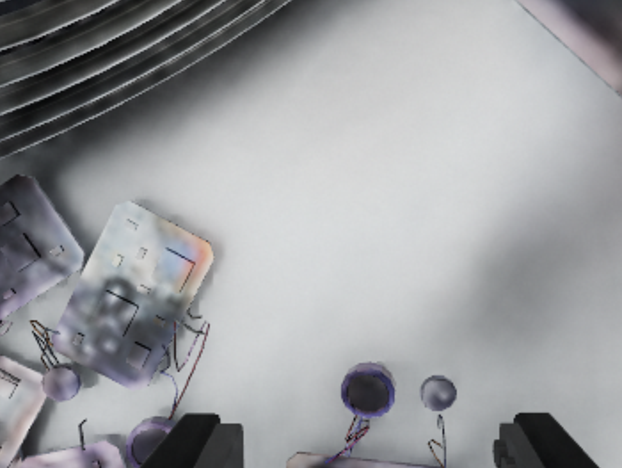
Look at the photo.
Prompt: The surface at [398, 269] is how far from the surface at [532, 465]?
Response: about 3.5 centimeters

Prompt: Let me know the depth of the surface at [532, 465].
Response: about 6.0 centimeters

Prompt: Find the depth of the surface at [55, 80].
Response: about 6.5 centimeters

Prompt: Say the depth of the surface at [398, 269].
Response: about 8.8 centimeters

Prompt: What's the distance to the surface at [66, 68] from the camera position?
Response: about 6.6 centimeters

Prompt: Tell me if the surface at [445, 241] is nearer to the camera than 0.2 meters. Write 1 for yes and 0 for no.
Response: 1

